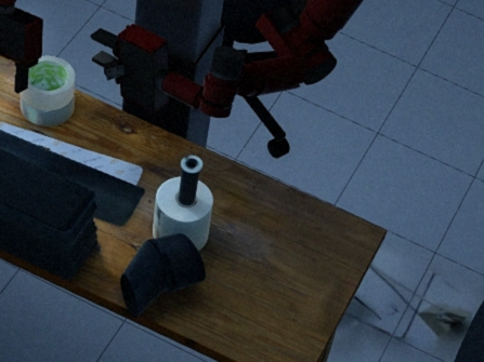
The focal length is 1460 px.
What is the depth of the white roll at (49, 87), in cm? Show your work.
Real span ~ 11.3 cm
Edges: (41, 110), (60, 58)
Span in the image = sqrt((60 - 41)**2 + (110 - 58)**2) = 55 px
Distance = focal length * real span / span in the image = 1460 * 11.3 / 55 = 300.0 cm
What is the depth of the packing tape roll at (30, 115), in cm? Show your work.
Real span ~ 10.0 cm
Edges: (21, 112), (73, 109)
Span in the image = sqrt((73 - 21)**2 + (112 - 109)**2) = 52 px
Distance = focal length * real span / span in the image = 1460 * 10.0 / 52 = 280.8 cm
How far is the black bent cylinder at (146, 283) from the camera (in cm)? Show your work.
Real span ~ 7.6 cm
Edges: (126, 269), (161, 293)
Span in the image = sqrt((161 - 126)**2 + (293 - 269)**2) = 42 px
Distance = focal length * real span / span in the image = 1460 * 7.6 / 42 = 264.2 cm
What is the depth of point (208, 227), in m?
2.731
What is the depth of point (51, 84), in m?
2.927
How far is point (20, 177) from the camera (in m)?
2.593
